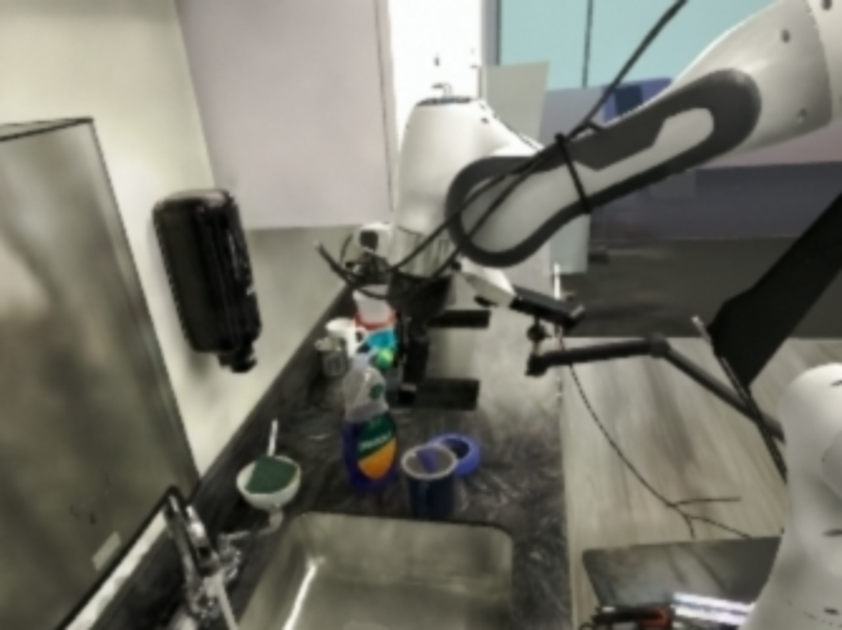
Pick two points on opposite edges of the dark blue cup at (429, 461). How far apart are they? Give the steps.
Physical span ≈ 9.4 cm
Endpoints: (401, 461), (456, 461)
Apparent span = 456 − 401 = 55 px
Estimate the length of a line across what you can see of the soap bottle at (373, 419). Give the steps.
Physical span ≈ 9.2 cm
Endpoints: (342, 419), (392, 419)
Apparent span = 392 − 342 = 50 px
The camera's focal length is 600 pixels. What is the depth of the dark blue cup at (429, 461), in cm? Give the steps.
Depth = focal length × physical span ÷ apparent span = 600 × 9.4 ÷ 55 = 102.5 cm
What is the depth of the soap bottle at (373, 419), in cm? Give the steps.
Depth = focal length × physical span ÷ apparent span = 600 × 9.2 ÷ 50 = 110.4 cm
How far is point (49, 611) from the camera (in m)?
0.440
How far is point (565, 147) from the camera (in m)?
0.503
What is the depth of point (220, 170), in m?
1.040
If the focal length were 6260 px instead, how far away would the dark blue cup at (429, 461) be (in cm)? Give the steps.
Depth = focal length × physical span ÷ apparent span = 6260 × 9.4 ÷ 55 = 1069.9 cm
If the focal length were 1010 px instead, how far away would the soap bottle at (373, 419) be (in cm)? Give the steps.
Depth = focal length × physical span ÷ apparent span = 1010 × 9.2 ÷ 50 = 185.8 cm
